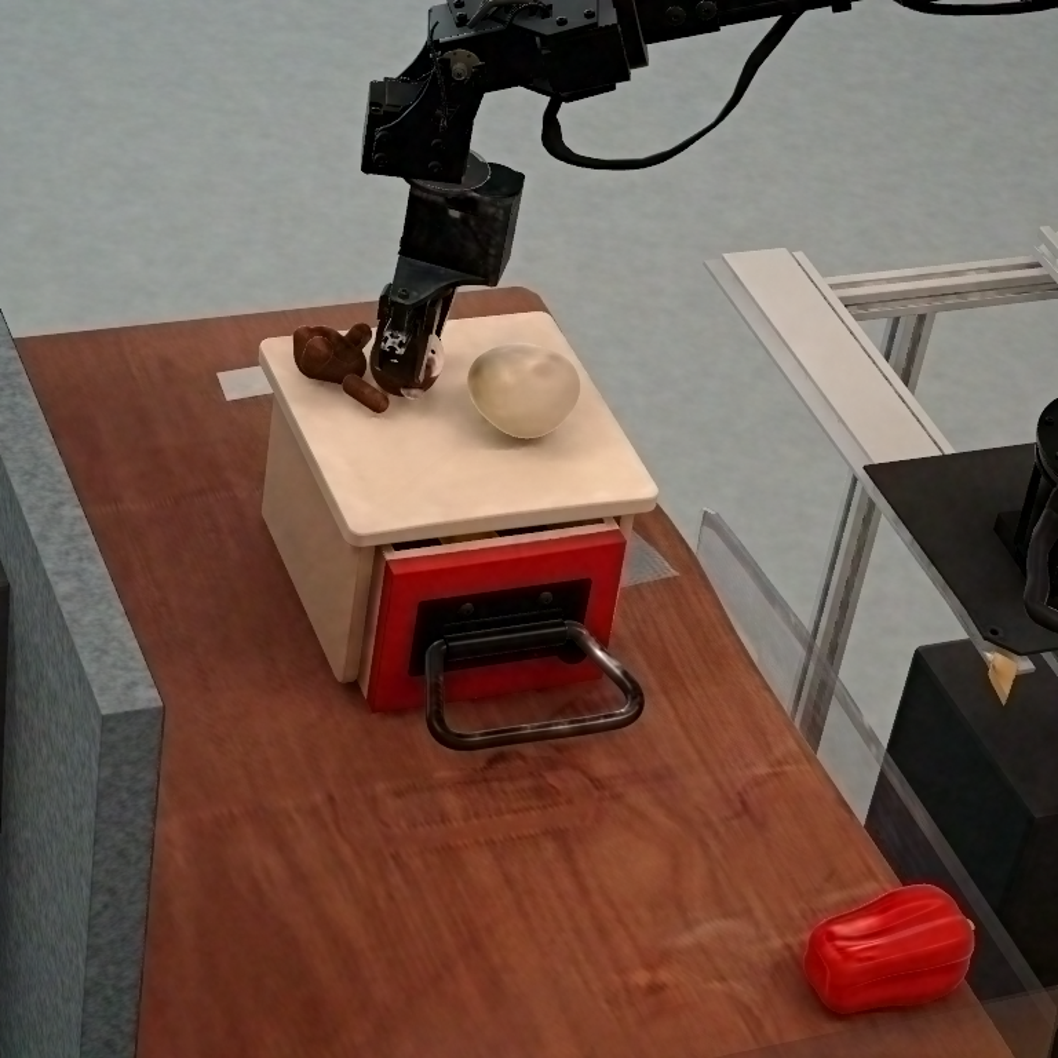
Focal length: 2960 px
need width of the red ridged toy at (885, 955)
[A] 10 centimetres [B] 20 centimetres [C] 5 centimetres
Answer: C
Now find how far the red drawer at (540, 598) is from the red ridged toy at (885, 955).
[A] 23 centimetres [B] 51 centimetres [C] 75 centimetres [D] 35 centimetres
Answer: A
